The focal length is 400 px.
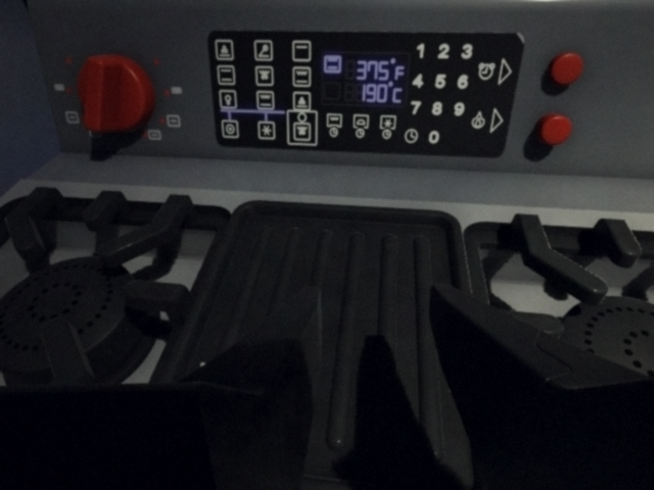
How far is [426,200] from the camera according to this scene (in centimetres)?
19.9

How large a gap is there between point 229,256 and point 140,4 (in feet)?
0.481

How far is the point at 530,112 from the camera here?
0.673 ft

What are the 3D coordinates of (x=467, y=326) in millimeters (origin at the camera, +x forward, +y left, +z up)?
(82, -29, -17)

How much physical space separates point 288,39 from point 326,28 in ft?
0.066

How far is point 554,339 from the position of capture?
0.231ft

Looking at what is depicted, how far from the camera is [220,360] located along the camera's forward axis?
6.6 centimetres

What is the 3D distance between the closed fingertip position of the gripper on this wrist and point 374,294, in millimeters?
46

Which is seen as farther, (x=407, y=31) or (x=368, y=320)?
(x=407, y=31)

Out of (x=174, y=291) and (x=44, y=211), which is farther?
(x=44, y=211)

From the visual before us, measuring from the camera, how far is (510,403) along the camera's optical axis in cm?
6.7

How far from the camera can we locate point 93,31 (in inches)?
8.54

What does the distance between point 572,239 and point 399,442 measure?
0.129m

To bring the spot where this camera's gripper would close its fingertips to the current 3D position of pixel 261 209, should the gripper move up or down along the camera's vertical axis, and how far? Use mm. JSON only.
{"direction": "up", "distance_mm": 33}

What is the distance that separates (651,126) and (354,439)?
0.210 meters

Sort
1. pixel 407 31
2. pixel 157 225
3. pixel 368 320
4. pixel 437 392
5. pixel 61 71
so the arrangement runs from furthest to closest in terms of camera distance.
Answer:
1. pixel 61 71
2. pixel 407 31
3. pixel 157 225
4. pixel 368 320
5. pixel 437 392

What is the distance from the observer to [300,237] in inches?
7.03

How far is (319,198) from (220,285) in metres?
0.070

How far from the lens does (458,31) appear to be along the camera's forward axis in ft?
0.641

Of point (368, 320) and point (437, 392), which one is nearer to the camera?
point (437, 392)

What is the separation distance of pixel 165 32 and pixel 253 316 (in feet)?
0.536

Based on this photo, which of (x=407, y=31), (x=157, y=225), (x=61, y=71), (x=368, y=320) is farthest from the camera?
(x=61, y=71)

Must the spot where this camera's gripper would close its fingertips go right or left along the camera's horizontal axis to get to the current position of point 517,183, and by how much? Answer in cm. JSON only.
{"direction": "right", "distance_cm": 8.6}

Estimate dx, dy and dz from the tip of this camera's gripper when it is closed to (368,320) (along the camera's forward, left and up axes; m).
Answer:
(0.038, -0.002, -0.011)

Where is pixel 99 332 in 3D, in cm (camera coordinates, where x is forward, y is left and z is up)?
(15.9, 9.0, -3.5)

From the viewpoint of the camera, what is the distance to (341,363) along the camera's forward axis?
0.440 feet

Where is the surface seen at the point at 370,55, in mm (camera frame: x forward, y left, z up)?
(204, -22, 96)
